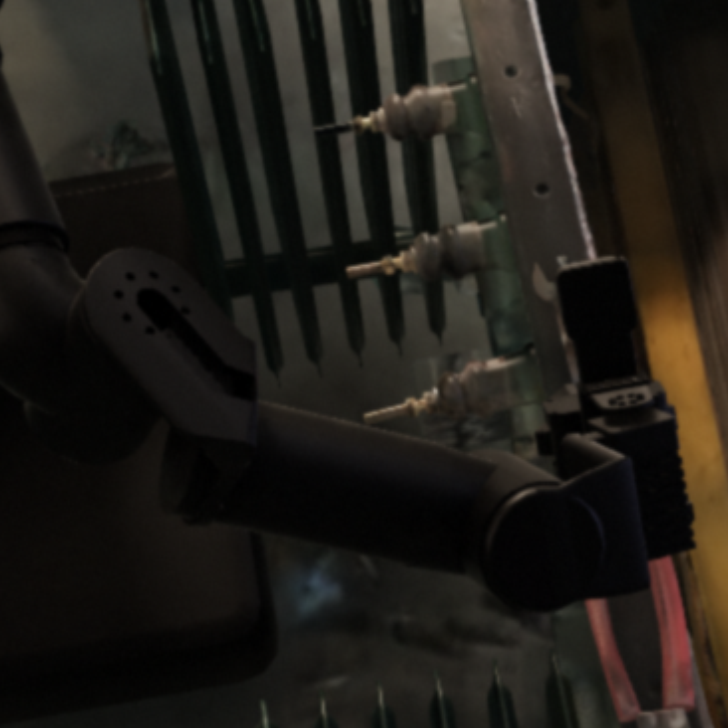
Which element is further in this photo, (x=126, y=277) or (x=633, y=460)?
(x=633, y=460)

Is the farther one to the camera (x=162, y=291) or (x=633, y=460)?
(x=633, y=460)

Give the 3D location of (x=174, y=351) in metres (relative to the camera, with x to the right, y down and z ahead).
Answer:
(-0.105, -0.007, 1.451)

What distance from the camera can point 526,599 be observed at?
4.940 feet

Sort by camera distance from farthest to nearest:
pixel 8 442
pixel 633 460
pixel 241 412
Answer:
pixel 8 442 → pixel 633 460 → pixel 241 412

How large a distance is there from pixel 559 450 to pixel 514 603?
0.199 meters

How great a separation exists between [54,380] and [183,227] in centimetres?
132.5

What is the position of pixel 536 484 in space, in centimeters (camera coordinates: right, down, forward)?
(9.9, 6.9, 150.6)

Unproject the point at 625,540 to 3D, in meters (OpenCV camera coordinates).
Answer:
(0.152, 0.102, 1.522)

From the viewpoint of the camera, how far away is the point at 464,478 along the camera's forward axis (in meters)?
1.533

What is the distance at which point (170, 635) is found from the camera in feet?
8.533

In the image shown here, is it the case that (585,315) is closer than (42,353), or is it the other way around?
(42,353)

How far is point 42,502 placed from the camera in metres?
2.668

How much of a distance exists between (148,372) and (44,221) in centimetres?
13.0

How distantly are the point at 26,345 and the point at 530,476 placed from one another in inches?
11.80

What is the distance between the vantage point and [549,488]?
1.502 m

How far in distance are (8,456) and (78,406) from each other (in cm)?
122.2

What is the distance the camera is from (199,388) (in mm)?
1444

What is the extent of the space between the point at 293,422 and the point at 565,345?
1.229 ft

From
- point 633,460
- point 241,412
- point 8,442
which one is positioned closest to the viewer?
point 241,412

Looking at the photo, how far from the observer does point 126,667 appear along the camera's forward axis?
2.606m

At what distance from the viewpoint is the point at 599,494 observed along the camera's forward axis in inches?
59.54

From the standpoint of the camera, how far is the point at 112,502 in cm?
266.3
